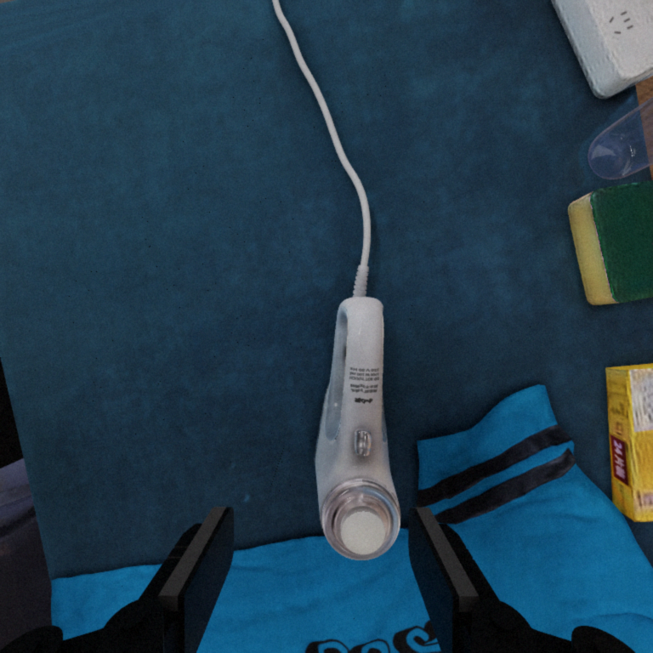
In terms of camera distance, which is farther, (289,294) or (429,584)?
(289,294)

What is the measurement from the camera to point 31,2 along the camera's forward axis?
0.959 feet

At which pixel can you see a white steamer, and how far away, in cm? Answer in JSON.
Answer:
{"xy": [354, 409], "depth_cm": 20.9}

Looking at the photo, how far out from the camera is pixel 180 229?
0.970 feet

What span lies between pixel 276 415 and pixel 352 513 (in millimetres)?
132

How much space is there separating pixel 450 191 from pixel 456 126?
67mm

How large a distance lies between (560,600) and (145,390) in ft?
1.585

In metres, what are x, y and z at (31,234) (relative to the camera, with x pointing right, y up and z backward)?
(-0.307, 0.096, -0.296)

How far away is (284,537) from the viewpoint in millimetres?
301

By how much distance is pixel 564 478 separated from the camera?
281 mm

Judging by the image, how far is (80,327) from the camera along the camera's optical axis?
298 mm

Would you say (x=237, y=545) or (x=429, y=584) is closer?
(x=429, y=584)

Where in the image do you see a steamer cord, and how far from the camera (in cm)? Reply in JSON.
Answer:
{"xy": [360, 279], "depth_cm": 25.1}

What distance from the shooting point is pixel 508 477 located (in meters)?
0.293

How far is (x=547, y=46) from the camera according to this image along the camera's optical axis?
0.957ft

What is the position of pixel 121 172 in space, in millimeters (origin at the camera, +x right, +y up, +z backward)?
(-212, 160, -295)

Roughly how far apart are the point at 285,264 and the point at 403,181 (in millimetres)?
149

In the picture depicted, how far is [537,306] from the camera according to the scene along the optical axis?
0.296 meters
